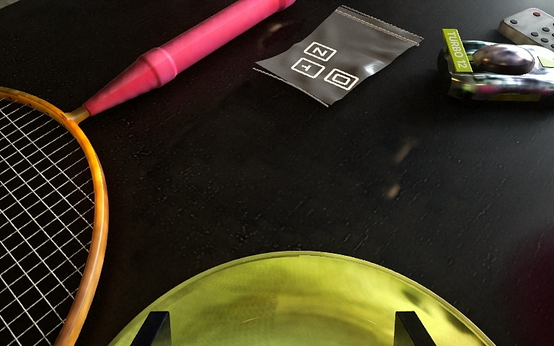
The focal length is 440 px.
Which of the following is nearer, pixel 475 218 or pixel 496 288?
pixel 496 288

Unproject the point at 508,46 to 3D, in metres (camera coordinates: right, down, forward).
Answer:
(0.160, -0.088, 0.301)

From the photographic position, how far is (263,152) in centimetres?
28.7

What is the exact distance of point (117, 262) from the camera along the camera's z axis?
0.238 m

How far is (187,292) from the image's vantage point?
0.193 metres

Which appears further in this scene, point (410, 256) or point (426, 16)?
point (426, 16)

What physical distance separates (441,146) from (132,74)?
8.55 inches

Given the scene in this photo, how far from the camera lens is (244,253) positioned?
9.47 inches

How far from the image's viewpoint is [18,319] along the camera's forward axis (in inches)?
8.62

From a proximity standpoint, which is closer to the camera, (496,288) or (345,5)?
(496,288)

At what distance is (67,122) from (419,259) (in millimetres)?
232

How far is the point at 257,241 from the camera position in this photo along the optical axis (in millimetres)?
245

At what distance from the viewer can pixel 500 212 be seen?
255 mm

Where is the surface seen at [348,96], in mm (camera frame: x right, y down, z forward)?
(52, -56, 321)

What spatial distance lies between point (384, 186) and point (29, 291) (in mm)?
207

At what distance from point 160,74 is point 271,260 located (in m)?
0.179

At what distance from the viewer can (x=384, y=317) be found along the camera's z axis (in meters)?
0.206
